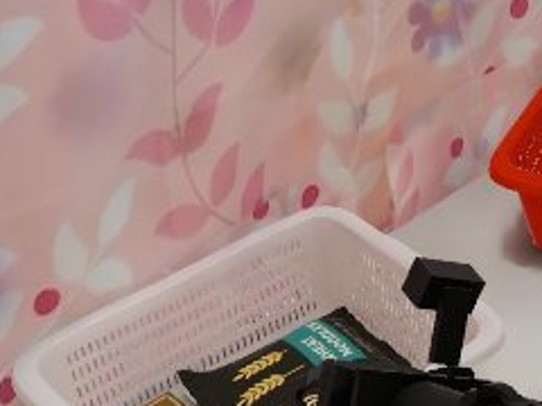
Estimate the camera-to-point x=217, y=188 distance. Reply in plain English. The camera is 1.42 m from point x=217, y=188.
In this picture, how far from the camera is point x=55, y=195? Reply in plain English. Maybe 1.30 m.
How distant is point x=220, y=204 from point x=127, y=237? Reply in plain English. Somewhere around 0.10 m.
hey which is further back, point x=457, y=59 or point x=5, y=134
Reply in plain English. Point x=457, y=59.
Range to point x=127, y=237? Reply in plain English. Close to 1.38 m.
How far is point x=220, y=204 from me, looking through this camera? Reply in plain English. Somewhere near 1.43 m.
